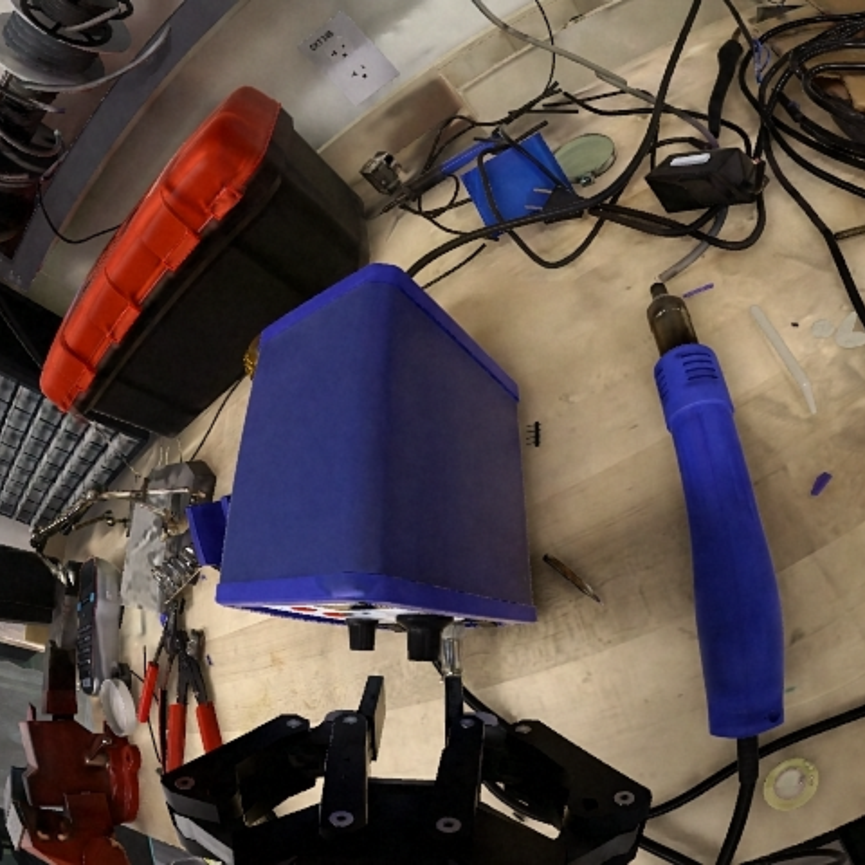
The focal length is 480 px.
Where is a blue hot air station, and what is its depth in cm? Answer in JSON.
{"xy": [381, 427], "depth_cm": 17.7}
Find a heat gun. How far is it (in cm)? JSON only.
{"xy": [734, 662], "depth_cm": 13.8}
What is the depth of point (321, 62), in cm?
45.3
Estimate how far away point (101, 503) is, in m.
0.755
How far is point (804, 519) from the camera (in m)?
0.184
